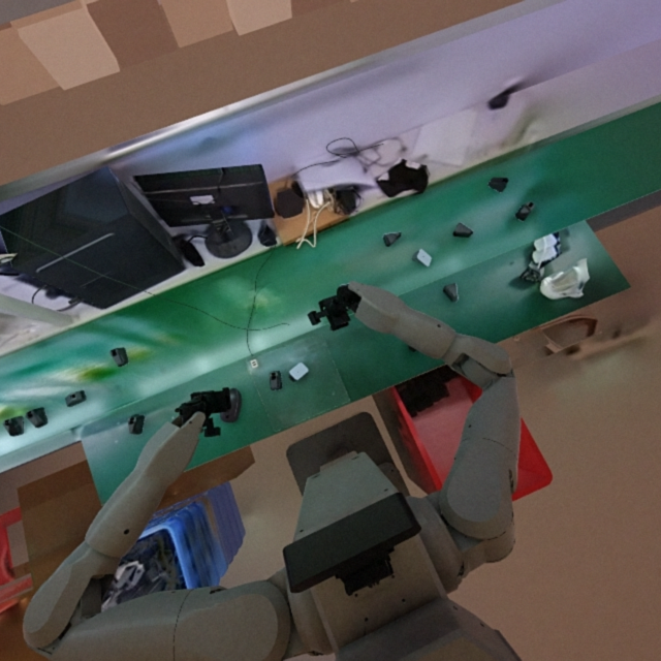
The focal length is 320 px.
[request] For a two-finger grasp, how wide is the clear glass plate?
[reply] approx. 300 millimetres
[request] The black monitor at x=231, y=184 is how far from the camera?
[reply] approx. 1063 millimetres
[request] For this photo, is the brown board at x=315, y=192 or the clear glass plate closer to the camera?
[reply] the clear glass plate
